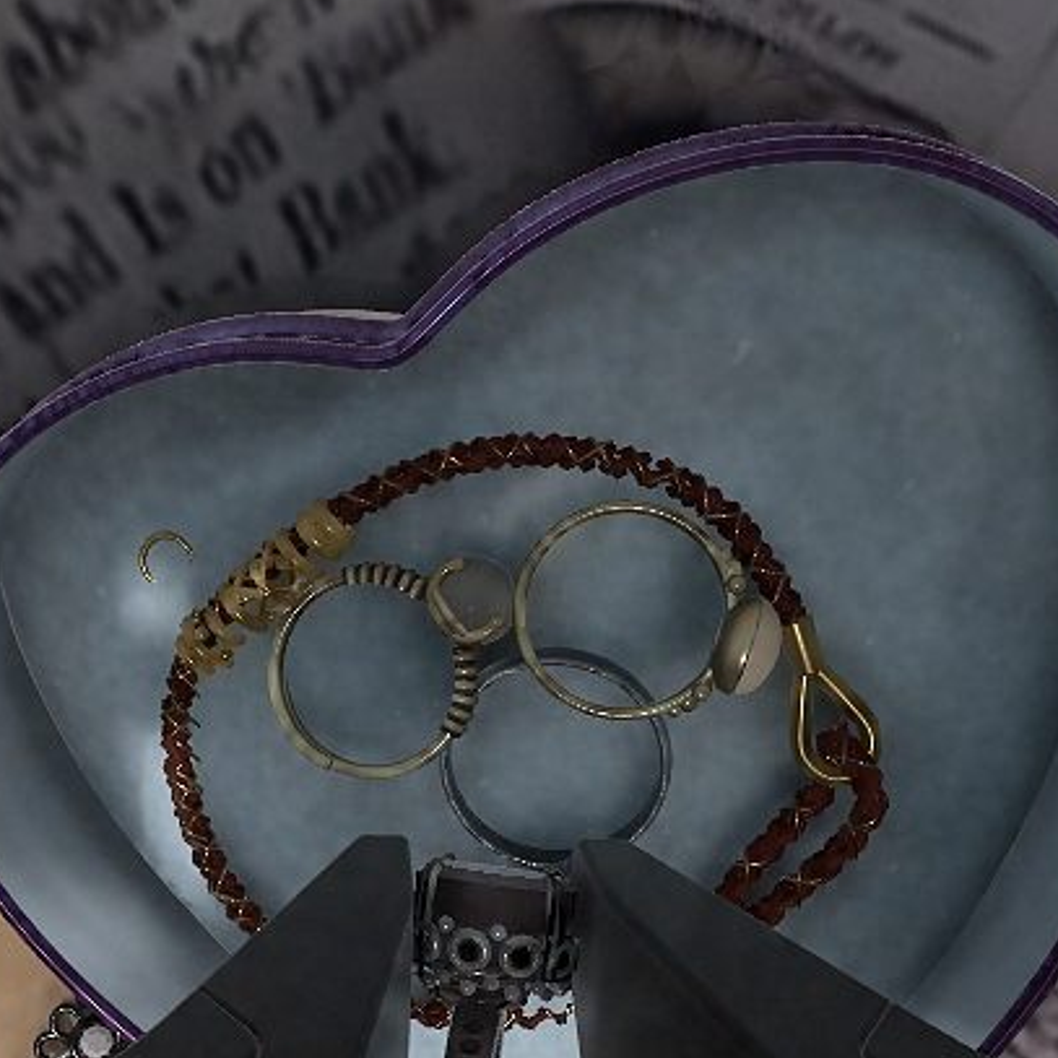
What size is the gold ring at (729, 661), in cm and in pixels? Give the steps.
True span ≈ 2.0 cm
Opposite edges: (520, 650), (740, 574)
Span in pixels = √((740 - 520)² + (650 - 574)²) = 233 px
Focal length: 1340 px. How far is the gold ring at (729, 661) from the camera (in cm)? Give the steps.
Distance = focal length · true span / span in pixels = 1340 · 2.0 / 233 = 11.5 cm
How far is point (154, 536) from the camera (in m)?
0.13
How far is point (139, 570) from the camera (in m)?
0.13
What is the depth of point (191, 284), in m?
0.14
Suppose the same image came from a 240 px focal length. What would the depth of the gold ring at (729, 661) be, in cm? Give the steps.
Distance = focal length · true span / span in pixels = 240 · 2.0 / 233 = 2.1 cm
